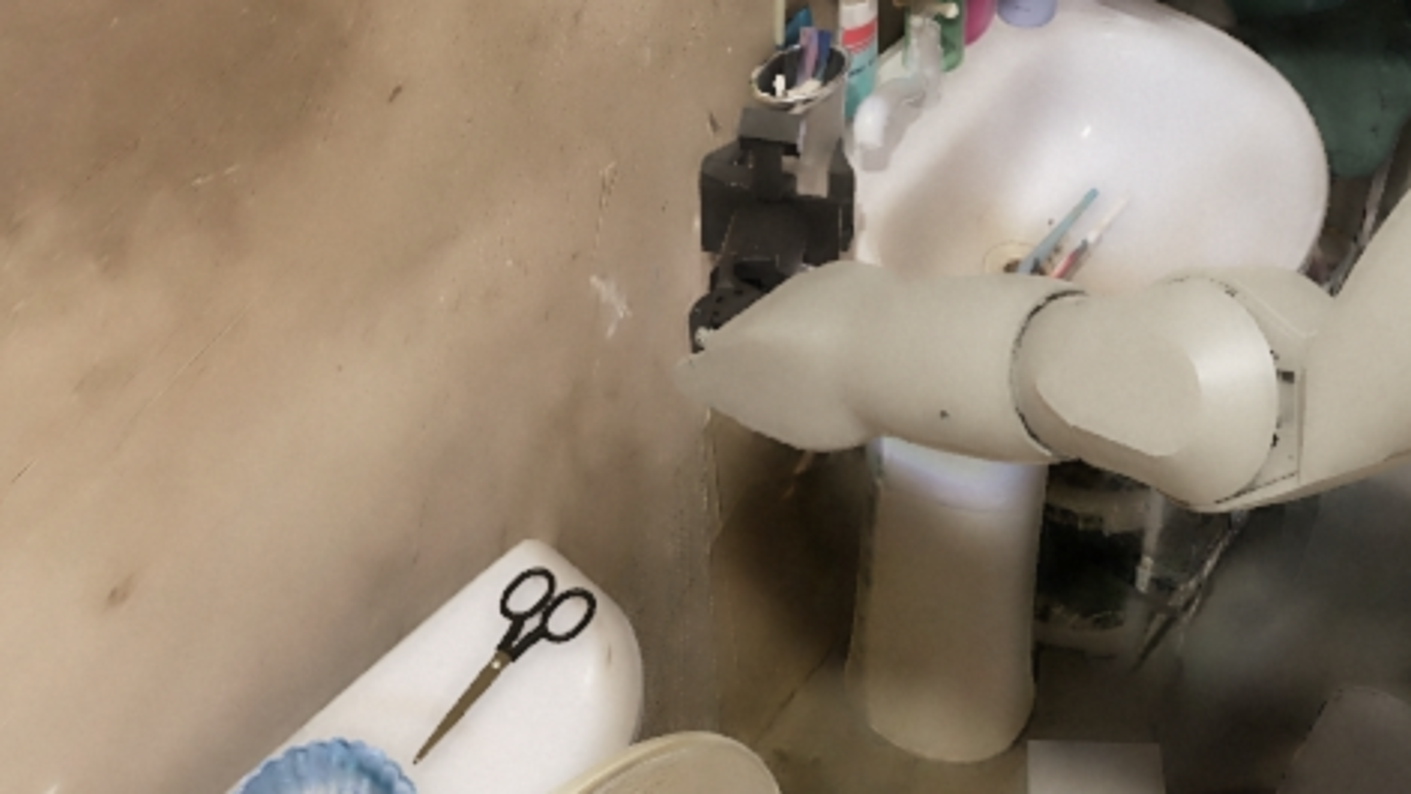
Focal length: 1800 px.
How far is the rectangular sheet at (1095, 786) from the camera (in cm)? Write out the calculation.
True size ≈ 15.1 cm
Opposite edges: (1028, 786), (1165, 786)
Apparent size = 1165 - 1028 = 137 px
Distance = focal length * true size / apparent size = 1800 * 15.1 / 137 = 198.4 cm
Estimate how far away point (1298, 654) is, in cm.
211.8
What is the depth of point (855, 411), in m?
1.062
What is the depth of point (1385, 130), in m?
1.733
